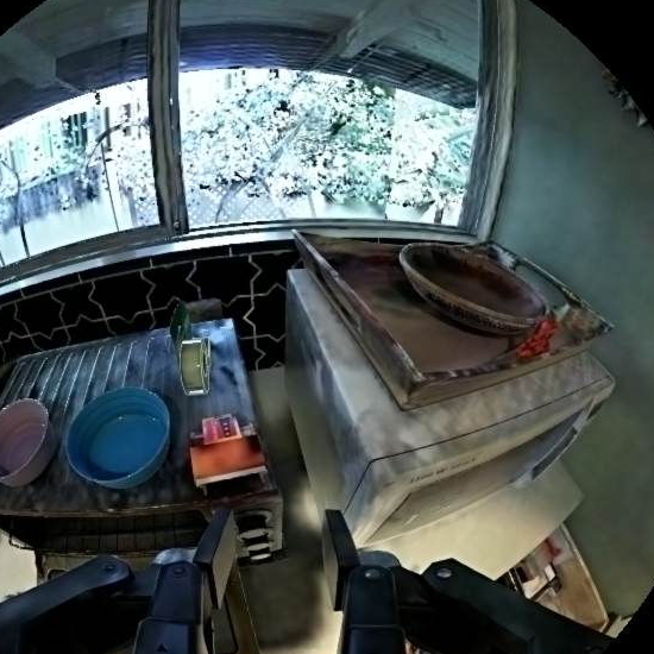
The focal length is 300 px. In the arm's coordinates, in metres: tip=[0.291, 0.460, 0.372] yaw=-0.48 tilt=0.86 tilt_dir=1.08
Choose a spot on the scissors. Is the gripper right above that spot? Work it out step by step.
Scissors: at (516, 352)
Going straight down, the gripper lands at: (281, 593)
Offset right in the picture ≈ 0.283 m
Offset up in the picture ≈ 0.187 m
Picture right, in the arm's axes = (cos(yaw), sin(yaw)) = (cos(-0.48), sin(-0.48)) = (0.887, -0.462)
Picture up, in the arm's axes = (-sin(yaw), cos(yaw)) = (0.462, 0.887)
Move = offset right × picture right + offset up × picture up = 0.283 × (0.887, -0.462) + 0.187 × (0.462, 0.887) = (0.337, 0.035) m
Goal = tip + move = (0.291, 0.460) + (0.337, 0.035) = (0.628, 0.495) m
Length of the move = √(0.337² + 0.035²) = 0.339 m
Lined up (within 0.02 m)? 0.339 ≥ 0.02, so no
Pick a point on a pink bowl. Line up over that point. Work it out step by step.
Pink bowl: at (8, 433)
Going straight down, the gripper lands at: (281, 593)
Offset right in the picture ≈ -0.352 m
Offset up in the picture ≈ 0.094 m
Picture right, in the arm's axes = (cos(yaw), sin(yaw)) = (cos(-0.48), sin(-0.48)) = (0.887, -0.462)
Picture up, in the arm's axes = (-sin(yaw), cos(yaw)) = (0.462, 0.887)
Move = offset right × picture right + offset up × picture up = -0.352 × (0.887, -0.462) + 0.094 × (0.462, 0.887) = (-0.269, 0.246) m
Goal = tip + move = (0.291, 0.460) + (-0.269, 0.246) = (0.022, 0.706) m
Length of the move = √((-0.269)² + 0.246²) = 0.365 m
Lined up to begin with (within 0.02 m)? 0.365 ≥ 0.02, so no
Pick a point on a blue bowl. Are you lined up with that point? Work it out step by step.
Blue bowl: at (121, 425)
Going straight down, the gripper lands at: (281, 593)
Offset right in the picture ≈ -0.184 m
Offset up in the picture ≈ 0.141 m
Picture right, in the arm's axes = (cos(yaw), sin(yaw)) = (cos(-0.48), sin(-0.48)) = (0.887, -0.462)
Picture up, in the arm's axes = (-sin(yaw), cos(yaw)) = (0.462, 0.887)
Move = offset right × picture right + offset up × picture up = -0.184 × (0.887, -0.462) + 0.141 × (0.462, 0.887) = (-0.098, 0.210) m
Goal = tip + move = (0.291, 0.460) + (-0.098, 0.210) = (0.193, 0.670) m
Length of the move = √((-0.098)² + 0.210²) = 0.232 m
Lined up (within 0.02 m)? 0.232 ≥ 0.02, so no
